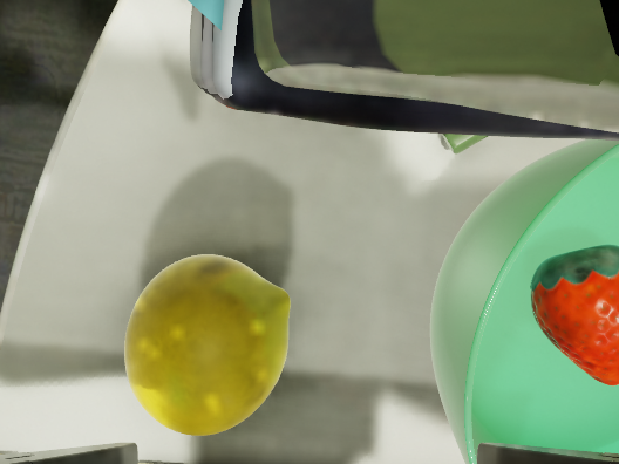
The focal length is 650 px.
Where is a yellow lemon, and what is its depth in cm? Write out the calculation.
Location: (179, 357)
Edge pixels: (158, 422), (250, 268)
Span in the image = √((250 - 158)² + (422 - 268)²) = 179 px
Actual span ≈ 5.7 cm
Distance from the camera = focal length · actual span / span in the image = 650 · 5.7 / 179 = 20.7 cm
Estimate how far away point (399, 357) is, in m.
0.27
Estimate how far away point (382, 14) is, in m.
0.03
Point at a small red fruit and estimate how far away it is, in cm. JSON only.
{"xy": [612, 332], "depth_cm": 22.6}
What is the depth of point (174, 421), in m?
0.20
